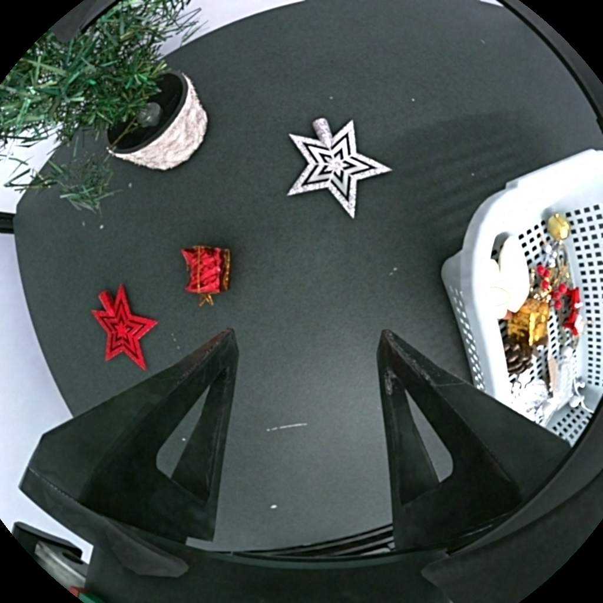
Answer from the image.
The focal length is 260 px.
Operator: whether the red gift box ornament seen at <201, 265> is farther from the viewer than pixel <325, 448>
True or false?
Robot: false
Operator: Work out how far pixel <247, 88> is from the camera's viewpoint. A rough figure will do.
Robot: Looking through the camera, pixel <247, 88> is about 8 inches away.
Operator: Could you tell me how far apart the red star ornament seen at <111, 309> and pixel <229, 568> really are? A rough figure will do.
Robot: Measured in 3D, the distance from the red star ornament seen at <111, 309> to pixel <229, 568> is 11 inches.
Operator: Tell me which of the gold gift box ornament seen at <520, 325> and the red star ornament seen at <111, 309> sits nearer to the lens.
Robot: Of the gold gift box ornament seen at <520, 325> and the red star ornament seen at <111, 309>, the one in front from the camera's view is the gold gift box ornament.
Operator: How far is the silver star ornament seen at <327, 141> from where the picture was taken? A rough figure will do.
Robot: In this image, the depth of the silver star ornament seen at <327, 141> is roughly 7 inches.
Operator: Along the viewing direction, how far away is pixel <106, 373>? A rough figure will do.
Robot: Measured from the camera, pixel <106, 373> is 9 inches away.
Operator: Estimate, in the real 3D scene, the distance from the gold gift box ornament seen at <520, 325> to the red gift box ornament seen at <201, 265>. A rough figure will do.
Robot: The vector from the gold gift box ornament seen at <520, 325> to the red gift box ornament seen at <201, 265> has a length of 11 inches.
Operator: At what distance from the camera does pixel <115, 261> appear? A rough figure will do.
Robot: The distance from the camera to pixel <115, 261> is 9 inches.
